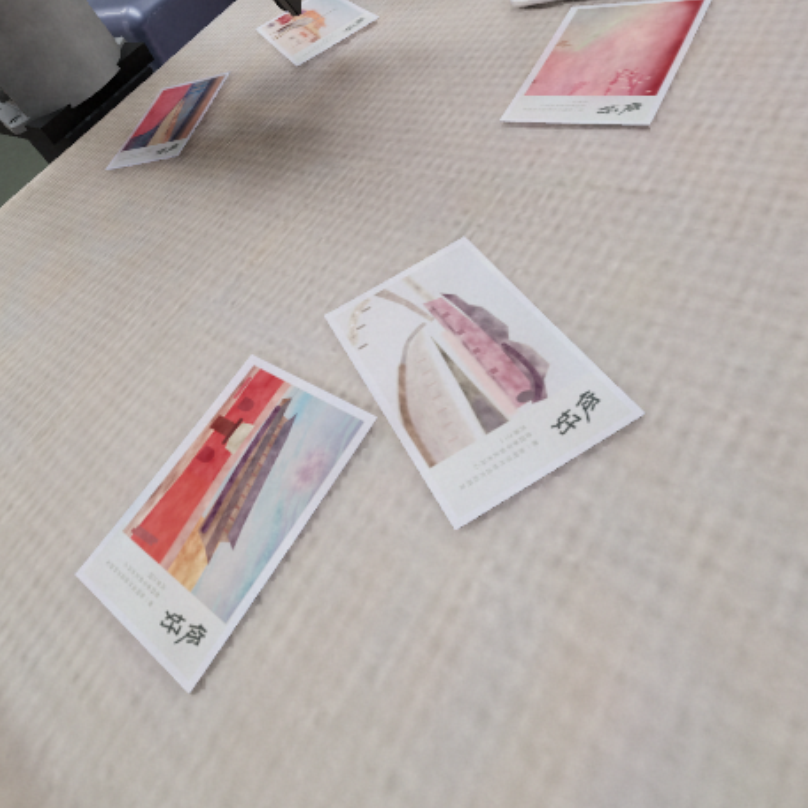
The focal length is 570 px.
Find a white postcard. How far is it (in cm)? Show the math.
Pixel: (504, 374)
Edge pixels: (389, 423), (552, 323)
Size in the image = √((552 − 389)² + (423 − 323)²) = 191 px
True size ≈ 9.0 cm
Depth = focal length × true size / size in the image = 570 × 9.0 / 191 = 26.9 cm
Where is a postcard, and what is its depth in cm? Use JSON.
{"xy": [337, 16], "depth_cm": 58.0}
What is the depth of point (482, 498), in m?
0.23
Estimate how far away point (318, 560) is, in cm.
24.2
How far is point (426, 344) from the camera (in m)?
0.29
